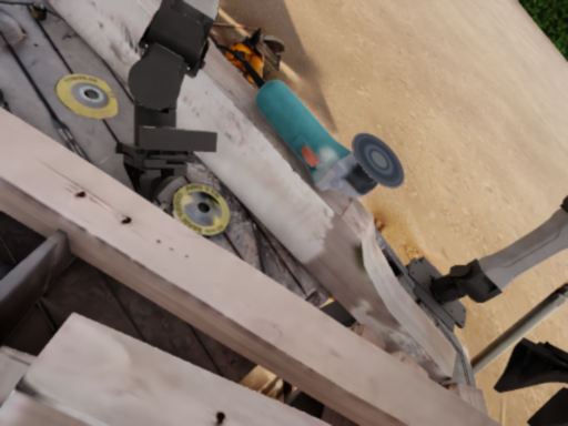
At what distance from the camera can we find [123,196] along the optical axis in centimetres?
44.0

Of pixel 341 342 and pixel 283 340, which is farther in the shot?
pixel 341 342

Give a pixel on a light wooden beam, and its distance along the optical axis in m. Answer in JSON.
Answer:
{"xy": [37, 161], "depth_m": 0.415}

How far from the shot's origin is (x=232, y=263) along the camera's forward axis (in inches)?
18.04

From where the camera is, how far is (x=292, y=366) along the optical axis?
44.8 cm

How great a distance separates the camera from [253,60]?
206.1cm

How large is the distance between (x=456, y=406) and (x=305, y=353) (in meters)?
0.24

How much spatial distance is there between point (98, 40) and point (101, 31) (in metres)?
0.02

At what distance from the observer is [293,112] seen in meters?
0.57

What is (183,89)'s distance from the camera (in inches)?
24.95

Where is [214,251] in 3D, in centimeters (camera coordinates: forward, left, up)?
(45.7, 8.8, -4.8)

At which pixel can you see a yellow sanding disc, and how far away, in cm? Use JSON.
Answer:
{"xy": [70, 83], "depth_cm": 62.5}

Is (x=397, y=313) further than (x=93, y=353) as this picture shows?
Yes

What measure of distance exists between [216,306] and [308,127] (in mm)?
311

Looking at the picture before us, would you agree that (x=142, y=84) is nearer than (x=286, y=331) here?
Yes

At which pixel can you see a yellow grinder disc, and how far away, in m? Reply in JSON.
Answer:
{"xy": [192, 194], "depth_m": 0.635}

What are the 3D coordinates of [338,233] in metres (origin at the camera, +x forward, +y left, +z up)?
(0.620, -0.094, -0.035)

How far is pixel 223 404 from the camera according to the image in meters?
0.33

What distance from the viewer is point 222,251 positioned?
1.514 feet

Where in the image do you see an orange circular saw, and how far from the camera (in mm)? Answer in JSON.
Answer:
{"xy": [272, 47], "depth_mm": 2170}

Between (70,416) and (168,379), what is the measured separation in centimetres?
8.2
